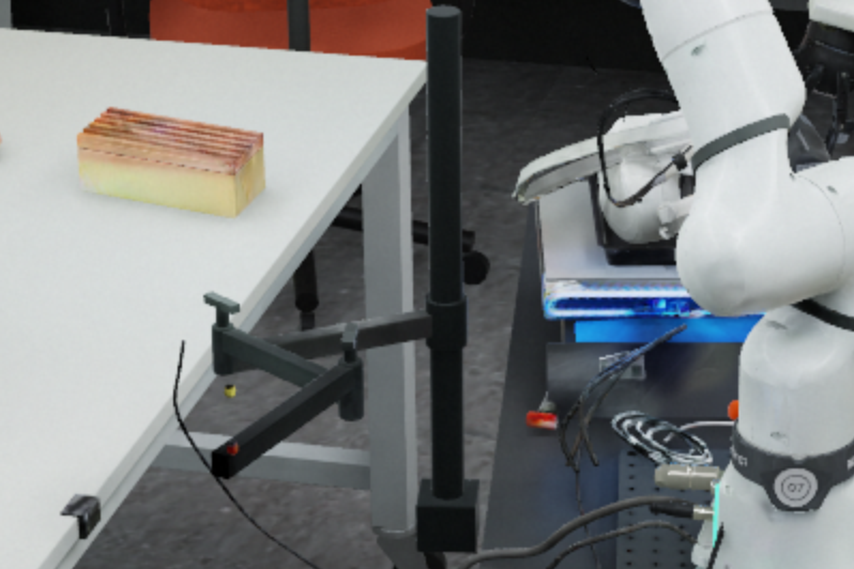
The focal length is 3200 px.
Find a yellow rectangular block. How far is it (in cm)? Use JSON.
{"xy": [174, 189], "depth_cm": 386.2}
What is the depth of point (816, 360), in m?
2.85
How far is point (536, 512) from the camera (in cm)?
319.1
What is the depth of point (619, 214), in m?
3.47
